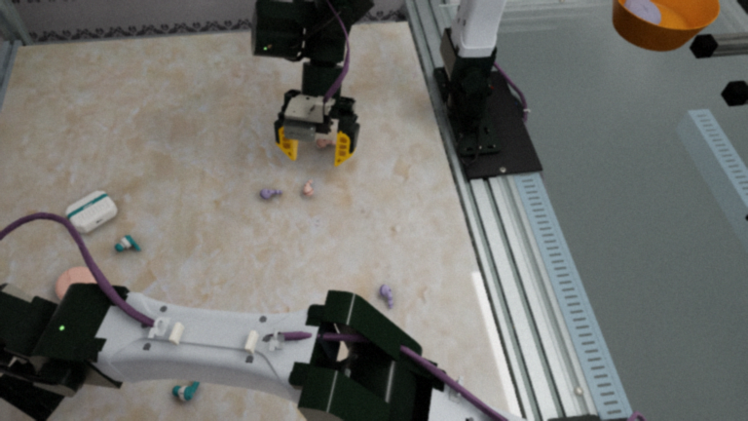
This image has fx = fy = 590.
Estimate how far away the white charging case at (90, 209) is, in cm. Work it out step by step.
True size ≈ 4.6 cm
Endpoints: (83, 197), (99, 224)
Size in pixels = √((99 − 83)² + (224 − 197)²) = 31 px
Distance = focal length × true size ÷ size in pixels = 590 × 4.6 ÷ 31 = 87.5 cm
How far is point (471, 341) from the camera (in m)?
0.774
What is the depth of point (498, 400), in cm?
73.2
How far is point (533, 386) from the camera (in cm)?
74.4
